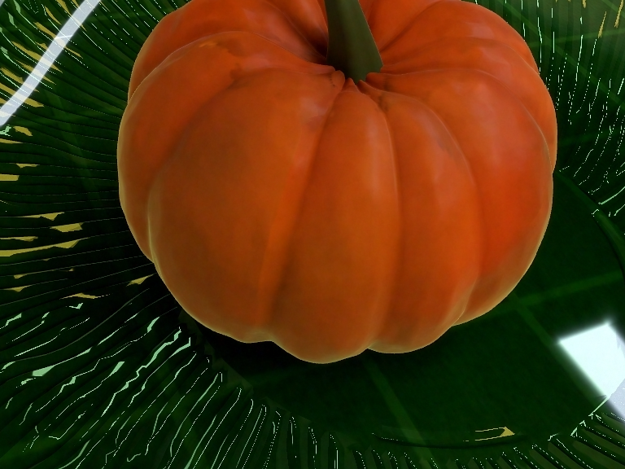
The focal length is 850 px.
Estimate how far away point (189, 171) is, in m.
0.14
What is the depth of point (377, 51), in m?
0.15
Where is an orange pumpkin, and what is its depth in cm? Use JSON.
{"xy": [317, 240], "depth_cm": 13.3}
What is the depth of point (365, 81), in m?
0.15
